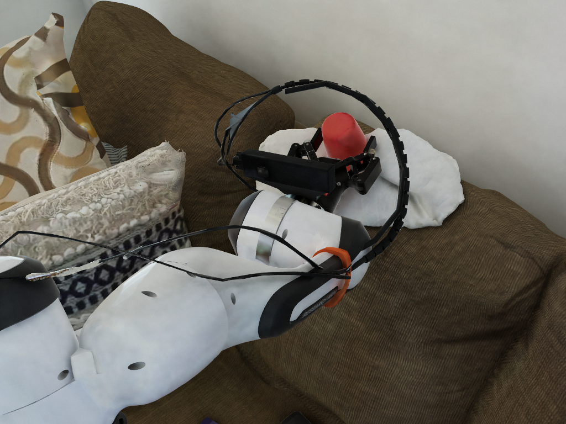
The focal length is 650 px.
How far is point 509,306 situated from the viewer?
2.979 ft

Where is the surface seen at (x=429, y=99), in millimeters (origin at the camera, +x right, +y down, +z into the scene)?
(265, -203, 1183)

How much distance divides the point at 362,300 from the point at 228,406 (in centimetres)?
38.2

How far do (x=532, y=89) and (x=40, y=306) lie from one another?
813mm

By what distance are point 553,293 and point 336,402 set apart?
15.63 inches

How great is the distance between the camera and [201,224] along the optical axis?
1.246m

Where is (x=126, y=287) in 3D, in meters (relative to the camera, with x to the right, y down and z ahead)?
(-0.136, 0.066, 0.567)

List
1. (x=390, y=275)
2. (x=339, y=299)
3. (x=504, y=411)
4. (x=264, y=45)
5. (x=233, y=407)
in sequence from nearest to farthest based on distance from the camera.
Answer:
(x=339, y=299) < (x=504, y=411) < (x=390, y=275) < (x=233, y=407) < (x=264, y=45)

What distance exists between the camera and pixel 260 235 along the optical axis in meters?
0.814

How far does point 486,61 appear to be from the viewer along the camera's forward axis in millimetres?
1052

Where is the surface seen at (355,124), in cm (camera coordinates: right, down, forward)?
(11.4, -13.8, 103.0)

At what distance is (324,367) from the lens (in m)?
1.076

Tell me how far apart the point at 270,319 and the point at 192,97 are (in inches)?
28.59

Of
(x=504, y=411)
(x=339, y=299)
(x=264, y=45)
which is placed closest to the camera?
(x=339, y=299)

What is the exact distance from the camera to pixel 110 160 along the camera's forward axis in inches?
53.58

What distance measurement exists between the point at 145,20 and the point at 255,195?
0.807m

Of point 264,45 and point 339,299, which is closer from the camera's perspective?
point 339,299

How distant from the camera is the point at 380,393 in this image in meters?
1.024

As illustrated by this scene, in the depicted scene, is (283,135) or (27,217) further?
(283,135)

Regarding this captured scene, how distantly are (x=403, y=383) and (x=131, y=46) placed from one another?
907 mm

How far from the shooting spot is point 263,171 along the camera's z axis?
3.064 feet

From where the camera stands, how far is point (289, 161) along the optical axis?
915 millimetres

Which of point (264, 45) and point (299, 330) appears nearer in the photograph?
point (299, 330)
